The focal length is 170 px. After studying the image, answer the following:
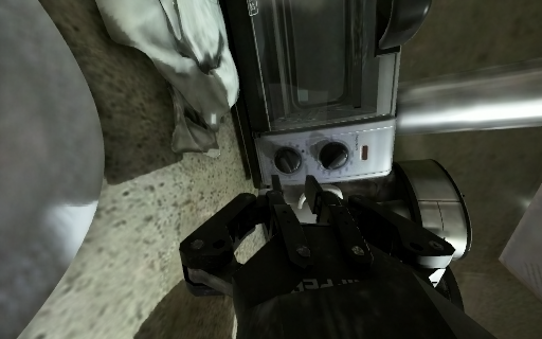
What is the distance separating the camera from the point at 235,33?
192 mm

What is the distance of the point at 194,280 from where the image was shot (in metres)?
0.08

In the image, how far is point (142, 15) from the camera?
4.17 inches

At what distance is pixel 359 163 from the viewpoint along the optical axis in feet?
0.73

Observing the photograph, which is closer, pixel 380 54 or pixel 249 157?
pixel 380 54

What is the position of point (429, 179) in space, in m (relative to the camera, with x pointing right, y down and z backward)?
(0.258, 0.016, -0.276)

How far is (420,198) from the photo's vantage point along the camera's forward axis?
0.850 feet

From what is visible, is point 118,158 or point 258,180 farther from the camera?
point 258,180

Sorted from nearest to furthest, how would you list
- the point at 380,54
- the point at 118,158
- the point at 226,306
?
the point at 118,158 < the point at 380,54 < the point at 226,306

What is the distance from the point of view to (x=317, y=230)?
95 mm

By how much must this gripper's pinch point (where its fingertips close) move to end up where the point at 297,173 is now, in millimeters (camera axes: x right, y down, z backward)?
(18, -9, -65)

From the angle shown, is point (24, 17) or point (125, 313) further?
point (125, 313)

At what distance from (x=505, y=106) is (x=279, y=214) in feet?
0.93

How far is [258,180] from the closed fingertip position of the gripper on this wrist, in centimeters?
9.8

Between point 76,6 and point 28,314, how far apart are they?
0.498 feet

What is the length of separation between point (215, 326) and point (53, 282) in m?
0.19

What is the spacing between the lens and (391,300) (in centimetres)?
3.8

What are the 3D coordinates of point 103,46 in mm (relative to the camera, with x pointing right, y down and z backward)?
(-106, -78, -107)

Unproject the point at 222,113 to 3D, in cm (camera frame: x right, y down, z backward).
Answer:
(-5.0, -5.8, -17.7)

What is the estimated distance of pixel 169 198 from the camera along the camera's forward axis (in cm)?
14.7

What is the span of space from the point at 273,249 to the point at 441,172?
0.35 metres

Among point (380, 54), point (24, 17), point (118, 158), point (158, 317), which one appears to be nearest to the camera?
point (24, 17)

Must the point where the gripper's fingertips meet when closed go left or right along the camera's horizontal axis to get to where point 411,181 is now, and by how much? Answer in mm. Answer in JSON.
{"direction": "right", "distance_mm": 213}

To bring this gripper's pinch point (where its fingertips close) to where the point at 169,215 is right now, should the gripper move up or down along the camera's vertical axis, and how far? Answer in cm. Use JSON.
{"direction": "down", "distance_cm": 2.5}

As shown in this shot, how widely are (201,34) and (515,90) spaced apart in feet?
1.05

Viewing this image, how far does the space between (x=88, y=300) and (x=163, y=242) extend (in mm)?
49

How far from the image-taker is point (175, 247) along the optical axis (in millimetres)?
151
